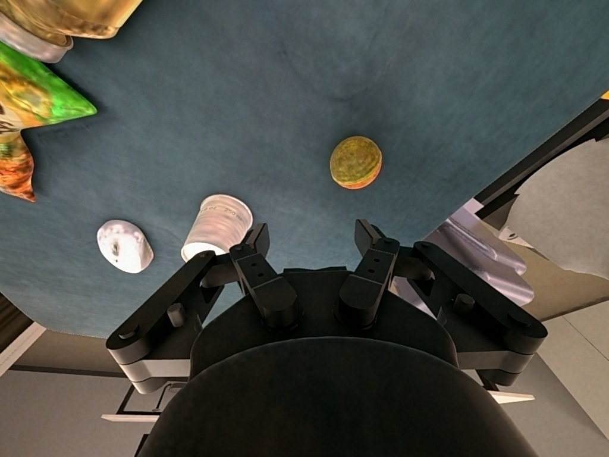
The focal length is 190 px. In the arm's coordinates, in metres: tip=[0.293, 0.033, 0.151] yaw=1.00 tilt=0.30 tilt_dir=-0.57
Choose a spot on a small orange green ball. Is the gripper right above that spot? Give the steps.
Small orange green ball: at (355, 164)
Where the gripper would land: (308, 174)
Offset right in the image: about 0.045 m
Offset up in the image: about 0.032 m
Image right, in the arm's axes = (cos(yaw), sin(yaw)) = (cos(1.00), sin(1.00)) = (0.540, 0.841)
Image up, in the arm's axes = (-sin(yaw), cos(yaw)) = (-0.841, 0.540)
Move = offset right * image right + offset up * image up = 0.045 * (0.540, 0.841) + 0.032 * (-0.841, 0.540) = (-0.003, 0.055) m
Target = tip + move = (0.293, 0.033) + (-0.003, 0.055) = (0.290, 0.088) m
Length of the move = sqrt((-0.003)^2 + 0.055^2) = 0.055 m
Lined up (within 0.02 m)? 0.055 >= 0.02, so no
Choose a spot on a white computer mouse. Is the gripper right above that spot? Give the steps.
White computer mouse: at (125, 249)
Where the gripper would land: (308, 174)
Offset right in the image: about -0.279 m
Offset up in the image: about -0.091 m
Image right, in the arm's axes = (cos(yaw), sin(yaw)) = (cos(1.00), sin(1.00)) = (0.540, 0.841)
Image up, in the arm's axes = (-sin(yaw), cos(yaw)) = (-0.841, 0.540)
Move = offset right * image right + offset up * image up = -0.279 * (0.540, 0.841) + (-0.091) * (-0.841, 0.540) = (-0.074, -0.284) m
Target = tip + move = (0.293, 0.033) + (-0.074, -0.284) = (0.219, -0.251) m
Length of the move = sqrt((-0.074)^2 + (-0.284)^2) = 0.293 m
Lined up (within 0.02 m)? 0.293 >= 0.02, so no
